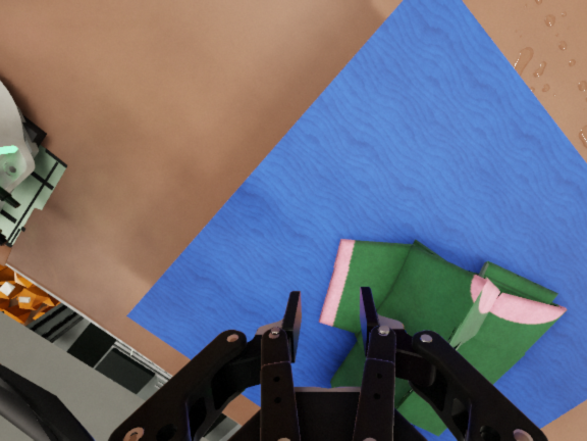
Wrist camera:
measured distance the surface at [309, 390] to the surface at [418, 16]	27.7 cm
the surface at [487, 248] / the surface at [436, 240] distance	5.4 cm
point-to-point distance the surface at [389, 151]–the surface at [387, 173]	2.0 cm
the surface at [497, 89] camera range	23.8 cm
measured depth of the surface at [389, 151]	26.7 cm
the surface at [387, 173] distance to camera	27.3 cm
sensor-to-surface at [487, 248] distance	28.2 cm
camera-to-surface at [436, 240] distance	28.6 cm
